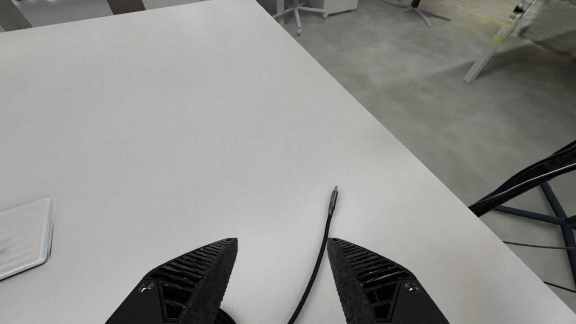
Compute the displacement from the fingertips to the point at [317, 270] in the end-effector frame. Don't use digits. right by thirty-four millimetres, down by seventy-five millimetres, forward by seventy millimetres
distance left right from fingers to the point at [29, 208]? Don't use digits. left by two hundred ninety-seven millimetres
Which direction along the image's vertical axis must the gripper shift to point at the point at [300, 310]? down
